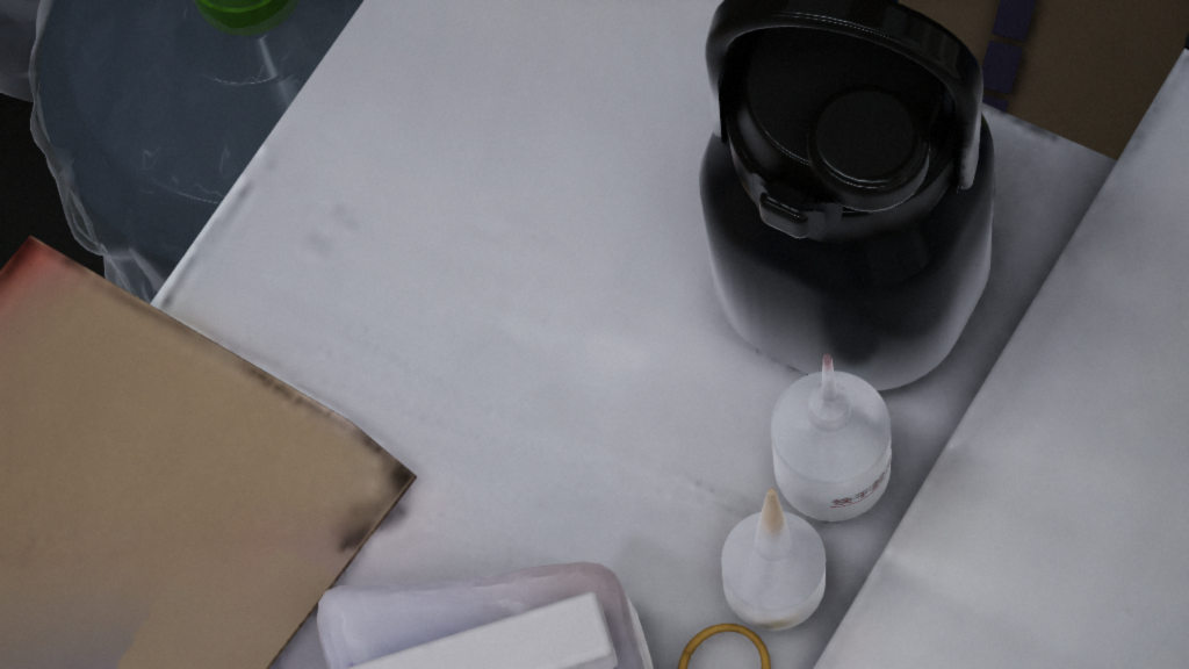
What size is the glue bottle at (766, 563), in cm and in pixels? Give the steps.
Real size: about 4.6 cm
Edges: (732, 530), (815, 609)
Size in the image = sqrt((815 - 732)^2 + (609 - 530)^2) = 115 px
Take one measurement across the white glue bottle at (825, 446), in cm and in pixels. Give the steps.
Real size: about 4.6 cm
Edges: (772, 450), (891, 442)
Size in the image = sqrt((891 - 772)^2 + (450 - 442)^2) = 119 px
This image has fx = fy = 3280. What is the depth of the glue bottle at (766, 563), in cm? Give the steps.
Depth = focal length * real size / size in the image = 3280 * 4.6 / 115 = 131.2 cm
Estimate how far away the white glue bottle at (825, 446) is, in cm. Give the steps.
Depth = focal length * real size / size in the image = 3280 * 4.6 / 119 = 126.8 cm
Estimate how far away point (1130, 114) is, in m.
2.04
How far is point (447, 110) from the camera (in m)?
1.38
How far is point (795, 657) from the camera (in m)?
1.28
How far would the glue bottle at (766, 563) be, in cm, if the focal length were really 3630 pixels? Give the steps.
Depth = focal length * real size / size in the image = 3630 * 4.6 / 115 = 145.2 cm
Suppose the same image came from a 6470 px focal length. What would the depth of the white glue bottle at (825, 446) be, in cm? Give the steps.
Depth = focal length * real size / size in the image = 6470 * 4.6 / 119 = 250.1 cm
